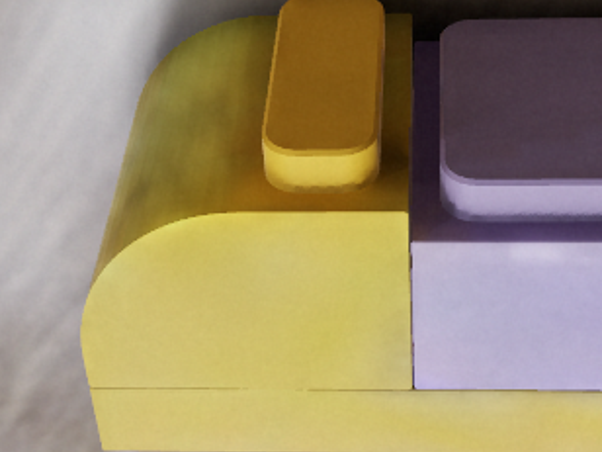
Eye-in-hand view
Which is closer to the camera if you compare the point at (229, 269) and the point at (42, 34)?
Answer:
point at (229, 269)
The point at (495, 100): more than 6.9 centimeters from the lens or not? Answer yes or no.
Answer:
yes
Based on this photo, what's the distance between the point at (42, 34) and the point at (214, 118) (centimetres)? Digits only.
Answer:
2.8
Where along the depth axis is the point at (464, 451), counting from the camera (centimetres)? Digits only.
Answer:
15.3
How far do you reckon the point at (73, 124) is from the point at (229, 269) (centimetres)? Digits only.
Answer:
4.0
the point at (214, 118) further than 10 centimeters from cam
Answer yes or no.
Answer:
yes
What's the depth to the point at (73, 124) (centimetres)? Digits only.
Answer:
17.0
